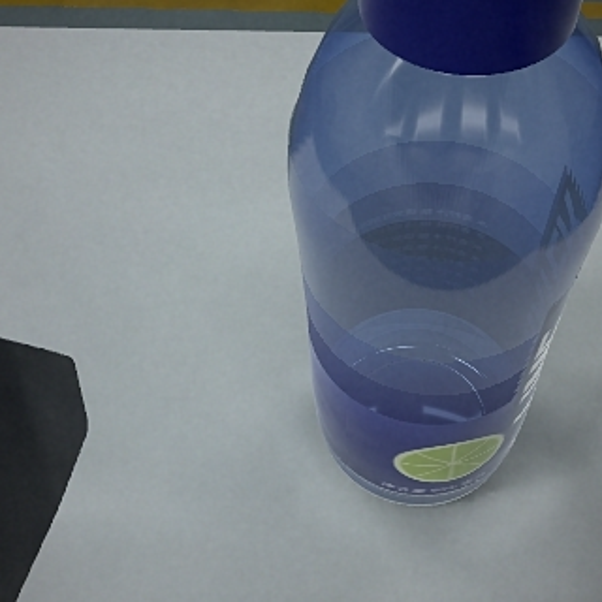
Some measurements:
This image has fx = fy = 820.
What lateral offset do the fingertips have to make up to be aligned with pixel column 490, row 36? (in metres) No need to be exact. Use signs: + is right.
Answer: +0.02
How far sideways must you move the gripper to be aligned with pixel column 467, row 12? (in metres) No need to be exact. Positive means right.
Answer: +0.02
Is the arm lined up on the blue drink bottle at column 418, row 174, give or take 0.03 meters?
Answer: yes
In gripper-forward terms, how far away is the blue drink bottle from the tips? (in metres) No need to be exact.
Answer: 0.06
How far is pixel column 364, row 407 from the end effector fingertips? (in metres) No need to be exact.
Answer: 0.13
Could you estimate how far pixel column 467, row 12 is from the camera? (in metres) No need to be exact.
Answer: 0.13
